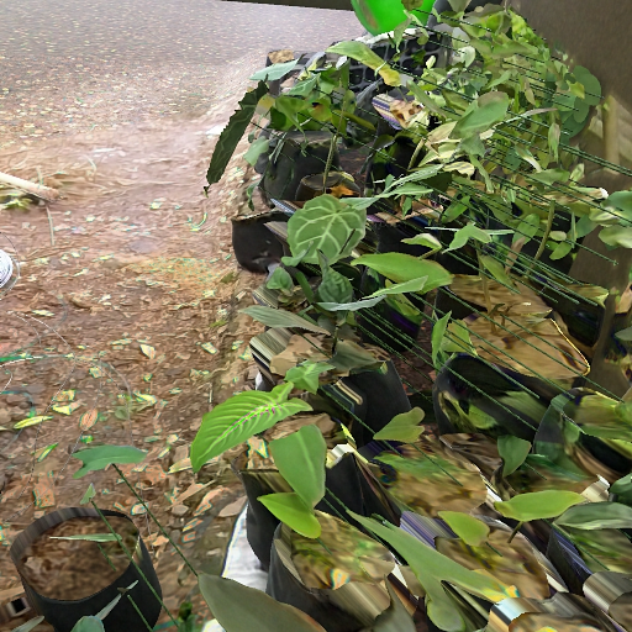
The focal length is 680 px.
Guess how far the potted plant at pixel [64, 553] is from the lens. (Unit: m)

0.657 m

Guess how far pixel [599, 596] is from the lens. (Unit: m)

0.594 m

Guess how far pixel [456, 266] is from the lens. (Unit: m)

1.295 m

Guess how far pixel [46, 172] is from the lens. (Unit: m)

1.826 m

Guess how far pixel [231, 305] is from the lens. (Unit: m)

1.270 m

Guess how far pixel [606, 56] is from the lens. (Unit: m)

1.106 m

